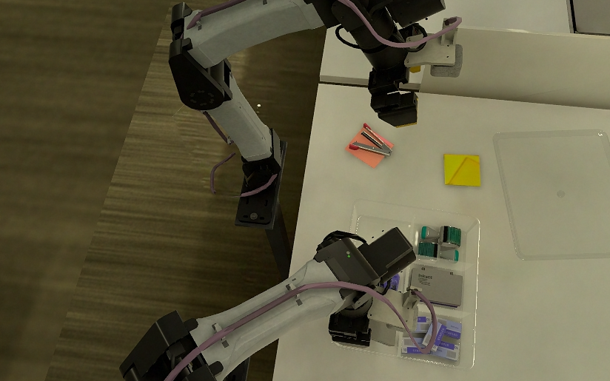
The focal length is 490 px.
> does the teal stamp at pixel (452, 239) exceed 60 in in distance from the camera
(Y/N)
N
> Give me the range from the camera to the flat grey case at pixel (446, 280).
37.4 in
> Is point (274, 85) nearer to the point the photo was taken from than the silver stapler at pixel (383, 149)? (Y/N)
N
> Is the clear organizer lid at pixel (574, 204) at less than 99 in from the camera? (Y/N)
Y
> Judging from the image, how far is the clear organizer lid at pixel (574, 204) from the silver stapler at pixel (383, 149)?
16.5 in
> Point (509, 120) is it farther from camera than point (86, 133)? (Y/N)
N
